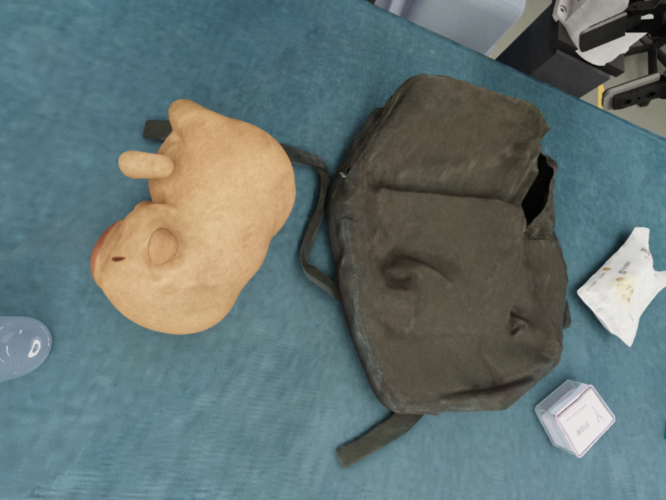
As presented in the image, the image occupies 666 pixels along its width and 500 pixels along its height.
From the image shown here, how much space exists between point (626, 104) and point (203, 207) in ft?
1.29

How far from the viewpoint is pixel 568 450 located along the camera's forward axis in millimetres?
418

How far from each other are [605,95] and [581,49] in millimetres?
92

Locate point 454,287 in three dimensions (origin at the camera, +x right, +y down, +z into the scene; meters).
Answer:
(0.155, 0.048, 0.391)

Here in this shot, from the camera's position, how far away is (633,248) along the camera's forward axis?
51.4 cm

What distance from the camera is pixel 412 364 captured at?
14.17 inches

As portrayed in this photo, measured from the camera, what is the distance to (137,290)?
21.0 centimetres

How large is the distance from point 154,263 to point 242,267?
6.6cm

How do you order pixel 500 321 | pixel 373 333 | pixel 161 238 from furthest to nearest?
pixel 500 321, pixel 373 333, pixel 161 238

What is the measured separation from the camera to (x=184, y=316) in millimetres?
225

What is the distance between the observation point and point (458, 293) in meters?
0.39

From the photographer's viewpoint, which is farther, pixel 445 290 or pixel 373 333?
pixel 445 290

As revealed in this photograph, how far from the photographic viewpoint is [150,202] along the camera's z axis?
0.31 meters

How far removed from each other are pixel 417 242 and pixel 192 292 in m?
0.28

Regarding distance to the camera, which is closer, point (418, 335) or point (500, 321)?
point (418, 335)

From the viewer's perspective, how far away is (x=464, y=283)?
39.9 centimetres

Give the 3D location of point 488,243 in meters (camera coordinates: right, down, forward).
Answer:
(0.211, -0.009, 0.417)
